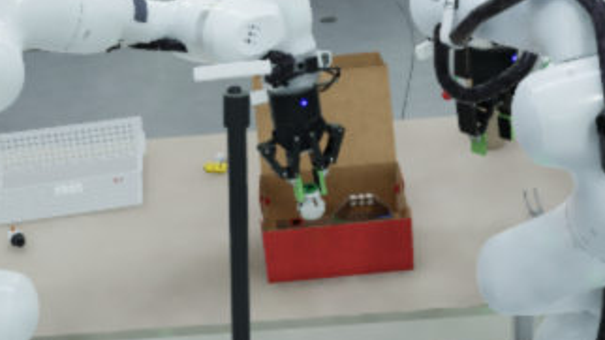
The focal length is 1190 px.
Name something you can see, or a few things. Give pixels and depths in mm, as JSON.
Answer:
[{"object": "white plastic basket", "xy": [74, 194], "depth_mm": 2069}]

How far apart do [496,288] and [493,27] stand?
31.8 centimetres

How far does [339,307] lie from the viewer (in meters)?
1.805

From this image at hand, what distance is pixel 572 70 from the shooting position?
3.961ft

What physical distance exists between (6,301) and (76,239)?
554 millimetres

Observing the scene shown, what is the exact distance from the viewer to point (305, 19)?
5.568ft

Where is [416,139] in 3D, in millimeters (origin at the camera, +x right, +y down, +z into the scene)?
(211, -56, 2227)

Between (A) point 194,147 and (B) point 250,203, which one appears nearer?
(B) point 250,203

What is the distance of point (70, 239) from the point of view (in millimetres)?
2025

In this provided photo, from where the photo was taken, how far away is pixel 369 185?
1980mm

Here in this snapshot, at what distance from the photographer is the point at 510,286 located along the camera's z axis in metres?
1.448

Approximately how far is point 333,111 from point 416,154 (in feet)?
0.924

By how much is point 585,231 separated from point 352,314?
577 mm

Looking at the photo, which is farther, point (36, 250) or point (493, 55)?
point (36, 250)

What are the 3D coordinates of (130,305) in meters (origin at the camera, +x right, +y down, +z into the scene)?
(-0.268, 0.211, 1.851)

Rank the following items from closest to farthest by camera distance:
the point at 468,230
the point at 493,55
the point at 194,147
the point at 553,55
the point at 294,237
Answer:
1. the point at 553,55
2. the point at 493,55
3. the point at 294,237
4. the point at 468,230
5. the point at 194,147

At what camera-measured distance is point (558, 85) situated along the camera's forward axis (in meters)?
1.196

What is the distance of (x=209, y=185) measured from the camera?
2.144m
